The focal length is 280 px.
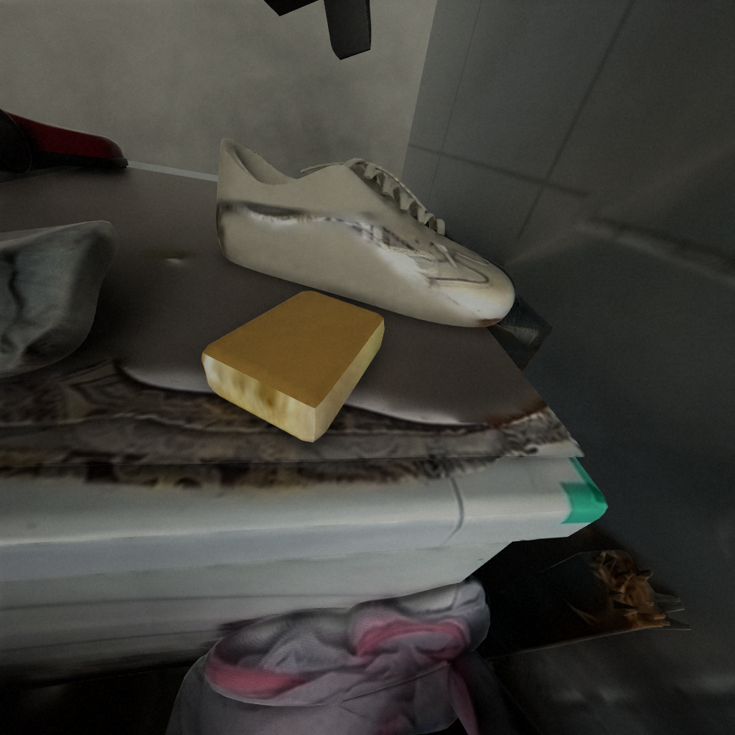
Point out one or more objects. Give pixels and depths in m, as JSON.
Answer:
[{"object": "yellow block", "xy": [255, 370], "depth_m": 0.102}, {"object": "white shoe", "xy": [423, 268], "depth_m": 0.192}]

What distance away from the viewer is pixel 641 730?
0.531 feet

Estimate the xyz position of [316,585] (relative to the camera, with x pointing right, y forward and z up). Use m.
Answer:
(-0.025, 0.140, -0.109)

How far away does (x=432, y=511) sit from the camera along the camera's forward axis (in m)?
0.104

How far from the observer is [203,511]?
90mm

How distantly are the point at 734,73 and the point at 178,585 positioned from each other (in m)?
0.354

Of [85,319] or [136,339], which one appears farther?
[136,339]

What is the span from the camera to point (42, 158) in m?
0.322

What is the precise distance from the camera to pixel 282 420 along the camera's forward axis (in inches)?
4.09

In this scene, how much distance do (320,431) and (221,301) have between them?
12.5 cm

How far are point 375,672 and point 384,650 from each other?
0.012m

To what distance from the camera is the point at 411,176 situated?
62.9 cm

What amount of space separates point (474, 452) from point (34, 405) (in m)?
0.174

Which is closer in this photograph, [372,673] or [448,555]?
[448,555]

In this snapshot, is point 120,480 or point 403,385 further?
point 403,385

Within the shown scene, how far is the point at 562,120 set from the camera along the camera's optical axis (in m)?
0.237

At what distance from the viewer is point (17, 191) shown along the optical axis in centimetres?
26.4

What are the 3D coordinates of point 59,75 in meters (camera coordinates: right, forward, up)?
(-0.592, 0.537, 0.563)
